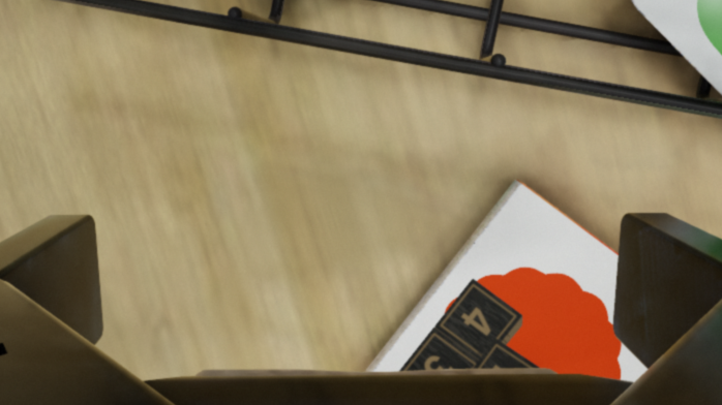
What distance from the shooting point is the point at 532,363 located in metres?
0.227

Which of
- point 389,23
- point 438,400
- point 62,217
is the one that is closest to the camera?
point 438,400

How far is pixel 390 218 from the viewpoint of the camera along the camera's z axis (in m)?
0.237

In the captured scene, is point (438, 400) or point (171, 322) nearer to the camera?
point (438, 400)

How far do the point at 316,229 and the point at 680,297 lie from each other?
153 millimetres

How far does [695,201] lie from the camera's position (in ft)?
0.755

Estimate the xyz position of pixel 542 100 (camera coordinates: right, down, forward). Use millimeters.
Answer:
(58, -32, 229)

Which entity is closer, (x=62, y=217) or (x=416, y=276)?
(x=62, y=217)

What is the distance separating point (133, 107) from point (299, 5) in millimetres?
65

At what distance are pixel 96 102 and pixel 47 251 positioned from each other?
15.4 cm

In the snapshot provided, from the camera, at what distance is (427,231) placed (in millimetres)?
237

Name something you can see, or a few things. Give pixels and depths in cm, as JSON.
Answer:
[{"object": "black rack", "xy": [156, 10], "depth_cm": 18.1}]

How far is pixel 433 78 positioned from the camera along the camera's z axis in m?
0.231

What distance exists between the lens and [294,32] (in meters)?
0.180

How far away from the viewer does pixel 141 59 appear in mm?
236

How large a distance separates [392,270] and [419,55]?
3.35 inches

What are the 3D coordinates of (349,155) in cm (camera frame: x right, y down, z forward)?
(-0.4, -1.5, 23.6)

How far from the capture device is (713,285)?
0.292 feet
